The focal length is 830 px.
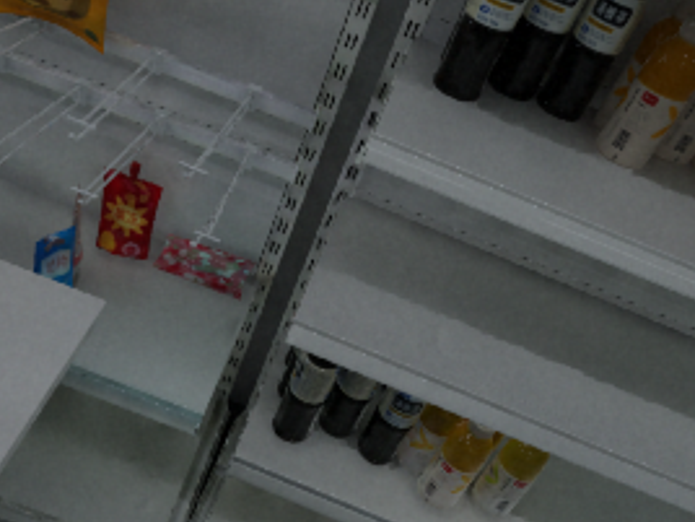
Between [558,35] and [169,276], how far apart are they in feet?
2.451

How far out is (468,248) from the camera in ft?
4.532

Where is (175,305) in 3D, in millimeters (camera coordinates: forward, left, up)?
(1396, 298, -77)

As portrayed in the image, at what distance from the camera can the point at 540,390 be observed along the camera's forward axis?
115.7 cm

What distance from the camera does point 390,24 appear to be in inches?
52.13

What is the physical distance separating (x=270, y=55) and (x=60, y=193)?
0.493 metres

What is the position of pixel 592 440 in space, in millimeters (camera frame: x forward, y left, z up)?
(1114, -321, -239)

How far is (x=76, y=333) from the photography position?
931 millimetres

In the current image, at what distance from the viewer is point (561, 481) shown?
4.831 ft

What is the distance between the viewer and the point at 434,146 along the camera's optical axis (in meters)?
0.967

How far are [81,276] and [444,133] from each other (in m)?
0.696

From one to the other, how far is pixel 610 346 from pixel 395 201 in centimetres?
40.5

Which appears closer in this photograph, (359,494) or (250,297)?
(359,494)

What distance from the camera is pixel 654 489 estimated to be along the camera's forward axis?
3.644ft

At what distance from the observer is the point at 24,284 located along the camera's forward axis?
96.2cm
